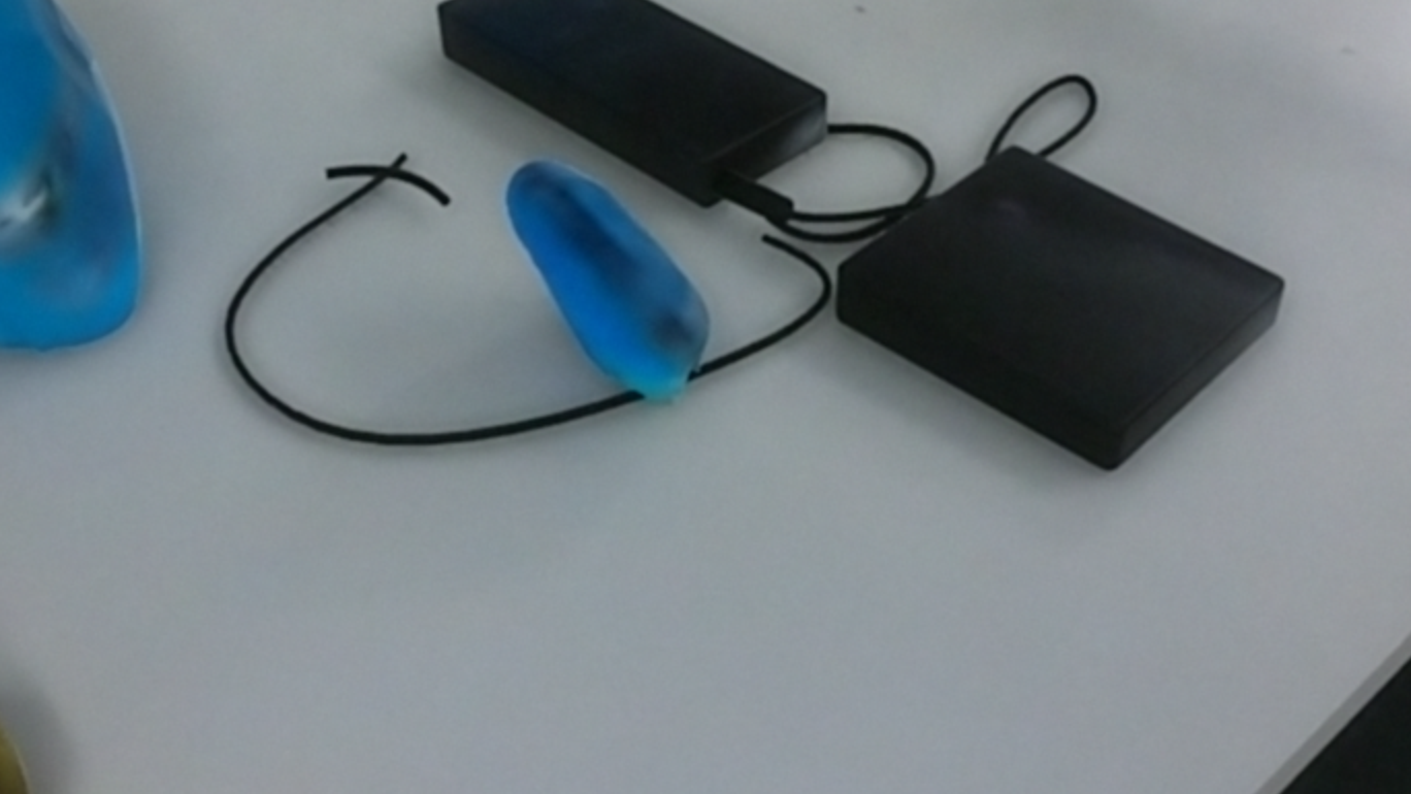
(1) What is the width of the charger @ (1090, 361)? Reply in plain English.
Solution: From the image, the width of the charger @ (1090, 361) is estimated at 5.9 inches.
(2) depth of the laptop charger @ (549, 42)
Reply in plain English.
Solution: The distance from the camera to the laptop charger @ (549, 42) is 35.4 inches.
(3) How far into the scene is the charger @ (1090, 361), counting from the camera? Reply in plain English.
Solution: The photo places the charger @ (1090, 361) at a depth of 28.3 inches.
